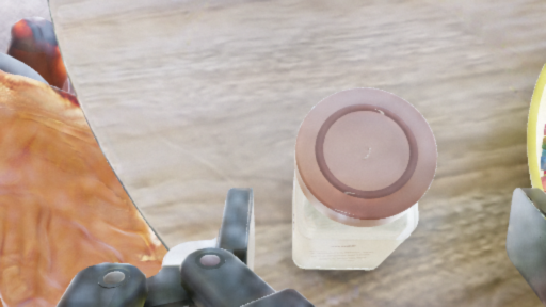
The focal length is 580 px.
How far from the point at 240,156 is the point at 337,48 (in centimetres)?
8.1

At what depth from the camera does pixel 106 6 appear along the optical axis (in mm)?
325

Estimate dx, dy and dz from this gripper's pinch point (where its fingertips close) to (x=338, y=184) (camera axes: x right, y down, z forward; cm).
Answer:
(-1.1, -0.5, 0.4)

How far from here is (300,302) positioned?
0.317ft

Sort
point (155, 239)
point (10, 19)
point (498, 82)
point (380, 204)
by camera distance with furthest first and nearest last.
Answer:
1. point (10, 19)
2. point (155, 239)
3. point (498, 82)
4. point (380, 204)

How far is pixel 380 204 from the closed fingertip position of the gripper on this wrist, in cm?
0.3

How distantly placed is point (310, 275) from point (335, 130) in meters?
0.111

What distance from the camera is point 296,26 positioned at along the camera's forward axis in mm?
319

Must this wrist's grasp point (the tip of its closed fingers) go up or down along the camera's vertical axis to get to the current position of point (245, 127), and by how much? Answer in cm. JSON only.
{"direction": "up", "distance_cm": 2.8}

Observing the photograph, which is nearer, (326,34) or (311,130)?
(311,130)

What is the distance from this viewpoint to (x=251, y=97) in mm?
305

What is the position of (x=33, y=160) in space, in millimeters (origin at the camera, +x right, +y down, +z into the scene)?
(-250, 7, 602)

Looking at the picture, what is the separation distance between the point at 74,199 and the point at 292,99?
0.415 metres

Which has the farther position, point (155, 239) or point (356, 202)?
point (155, 239)

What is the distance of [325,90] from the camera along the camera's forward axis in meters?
0.306

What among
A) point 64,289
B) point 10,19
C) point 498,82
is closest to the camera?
point 498,82

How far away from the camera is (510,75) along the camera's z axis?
1.010 ft

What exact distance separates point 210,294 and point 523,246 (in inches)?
3.64

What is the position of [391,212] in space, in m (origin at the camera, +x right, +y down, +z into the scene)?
(0.036, 0.018, 0.174)

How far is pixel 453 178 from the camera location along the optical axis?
0.289m

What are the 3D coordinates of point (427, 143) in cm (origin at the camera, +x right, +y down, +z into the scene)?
(4.8, -0.3, 18.1)

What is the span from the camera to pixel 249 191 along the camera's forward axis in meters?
0.156

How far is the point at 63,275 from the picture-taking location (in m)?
0.729

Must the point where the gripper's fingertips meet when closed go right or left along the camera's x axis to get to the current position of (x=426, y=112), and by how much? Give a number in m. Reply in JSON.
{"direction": "right", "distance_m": 0.049}

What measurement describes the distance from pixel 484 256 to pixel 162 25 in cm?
20.7

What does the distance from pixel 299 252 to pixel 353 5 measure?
154 millimetres

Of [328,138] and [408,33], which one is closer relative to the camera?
[328,138]
